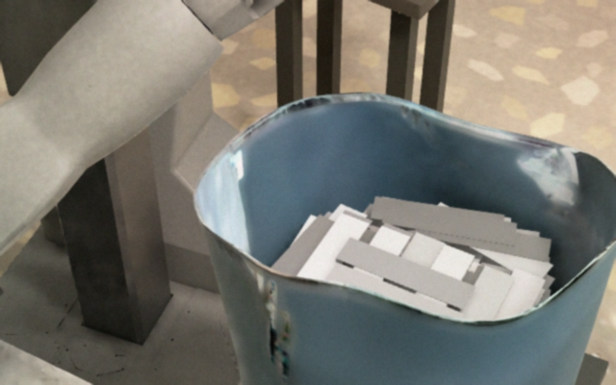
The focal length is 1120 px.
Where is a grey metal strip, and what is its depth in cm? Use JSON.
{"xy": [352, 249], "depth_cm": 124.6}
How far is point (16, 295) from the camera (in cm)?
200.2
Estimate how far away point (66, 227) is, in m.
1.768
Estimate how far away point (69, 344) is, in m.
1.925
